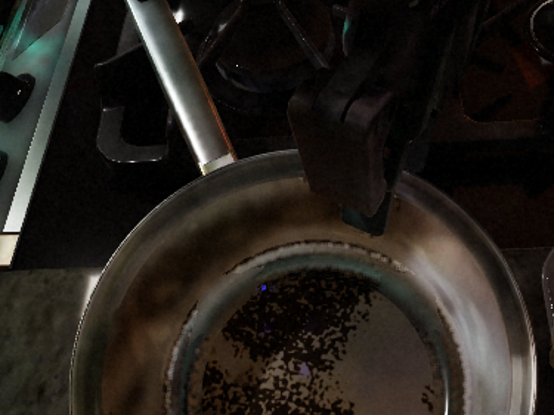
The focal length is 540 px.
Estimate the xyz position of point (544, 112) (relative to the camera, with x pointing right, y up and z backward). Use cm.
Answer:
(17.8, 6.3, -34.9)

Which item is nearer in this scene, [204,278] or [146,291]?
[146,291]

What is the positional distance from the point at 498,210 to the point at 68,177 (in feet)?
0.939

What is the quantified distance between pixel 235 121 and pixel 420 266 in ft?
0.574

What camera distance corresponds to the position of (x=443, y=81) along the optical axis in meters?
0.225

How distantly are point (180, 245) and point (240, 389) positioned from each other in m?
0.084

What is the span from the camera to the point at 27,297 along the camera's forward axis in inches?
13.51

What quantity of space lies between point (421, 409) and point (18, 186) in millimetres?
300

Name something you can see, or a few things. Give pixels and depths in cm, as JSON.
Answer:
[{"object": "stove knob", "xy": [12, 101], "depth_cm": 44.6}]

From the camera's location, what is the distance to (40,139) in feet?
1.325

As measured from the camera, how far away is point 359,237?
297 millimetres

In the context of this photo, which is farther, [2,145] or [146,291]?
[2,145]

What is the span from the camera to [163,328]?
0.281 metres

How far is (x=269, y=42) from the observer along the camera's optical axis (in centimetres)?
38.1

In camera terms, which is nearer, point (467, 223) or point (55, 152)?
point (467, 223)

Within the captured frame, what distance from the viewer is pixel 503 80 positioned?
368mm

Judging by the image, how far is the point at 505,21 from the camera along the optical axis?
33.0 cm

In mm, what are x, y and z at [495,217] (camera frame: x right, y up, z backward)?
(132, -6, -317)
